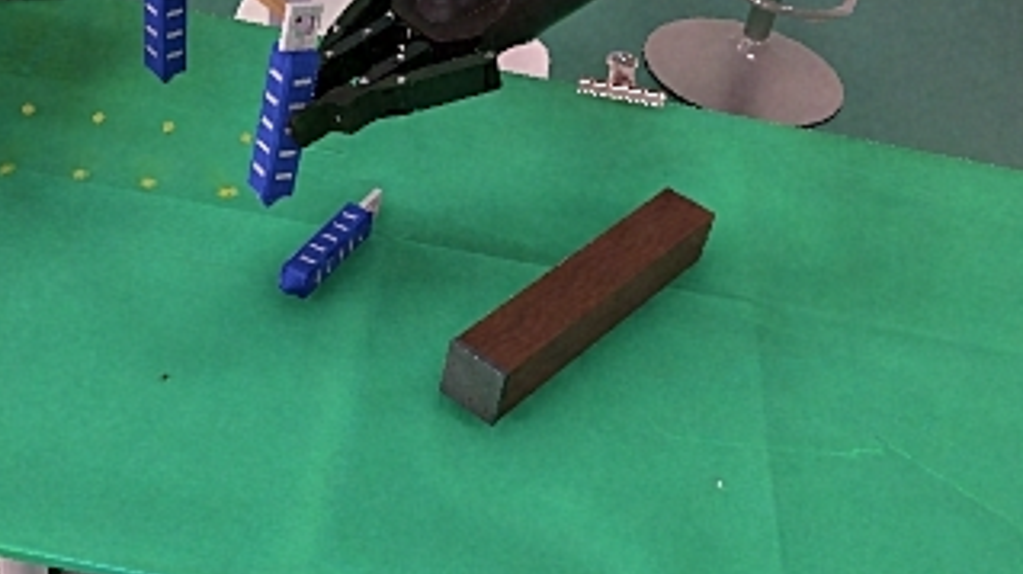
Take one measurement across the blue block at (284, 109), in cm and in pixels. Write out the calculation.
True size ≈ 11.9 cm
Opposite edges: (265, 204), (306, 3)
Size in the image = √((306 − 265)² + (204 − 3)²) = 205 px
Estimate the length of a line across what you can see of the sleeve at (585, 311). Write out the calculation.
True size ≈ 6.0 cm
Opposite edges: (551, 269), (605, 336)
Size in the image = √((605 − 551)² + (336 − 269)²) = 86 px
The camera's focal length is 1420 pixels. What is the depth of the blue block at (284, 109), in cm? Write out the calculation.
Distance from the camera = focal length × true size / size in the image = 1420 × 11.9 / 205 = 82.4 cm
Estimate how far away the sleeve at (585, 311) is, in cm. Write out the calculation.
Distance from the camera = focal length × true size / size in the image = 1420 × 6.0 / 86 = 99.1 cm
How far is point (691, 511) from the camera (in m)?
0.85
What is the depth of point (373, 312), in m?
0.94
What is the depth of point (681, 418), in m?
0.91
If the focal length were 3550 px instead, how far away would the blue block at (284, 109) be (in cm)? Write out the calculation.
Distance from the camera = focal length × true size / size in the image = 3550 × 11.9 / 205 = 206.1 cm
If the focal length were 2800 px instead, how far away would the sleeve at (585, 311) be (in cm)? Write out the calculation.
Distance from the camera = focal length × true size / size in the image = 2800 × 6.0 / 86 = 195.3 cm
